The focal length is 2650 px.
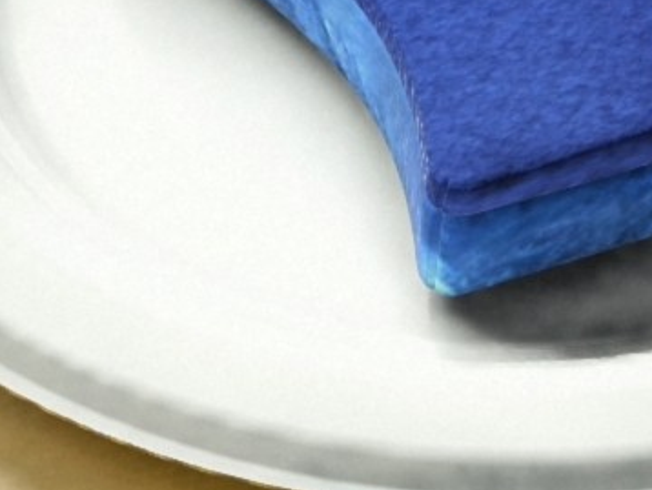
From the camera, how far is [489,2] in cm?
27.0

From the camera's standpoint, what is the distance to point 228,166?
0.288 metres

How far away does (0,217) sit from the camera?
265 mm

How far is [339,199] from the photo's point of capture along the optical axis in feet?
0.934

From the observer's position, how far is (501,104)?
0.261 m

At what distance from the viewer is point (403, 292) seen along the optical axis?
0.276 meters

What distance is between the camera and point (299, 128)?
29.2cm

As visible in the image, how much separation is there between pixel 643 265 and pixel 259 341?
4.6 cm

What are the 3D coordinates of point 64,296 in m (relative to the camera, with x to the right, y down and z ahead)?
(-0.025, 0.005, 0.255)

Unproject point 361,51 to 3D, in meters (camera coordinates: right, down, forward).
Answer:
(0.004, -0.021, 0.283)

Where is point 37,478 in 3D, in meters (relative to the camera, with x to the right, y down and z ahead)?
(-0.028, 0.023, 0.261)

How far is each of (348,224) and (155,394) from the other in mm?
43

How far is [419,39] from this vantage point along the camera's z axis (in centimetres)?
26.8

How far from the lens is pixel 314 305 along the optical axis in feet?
0.901

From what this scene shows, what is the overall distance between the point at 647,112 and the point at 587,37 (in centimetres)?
1.1
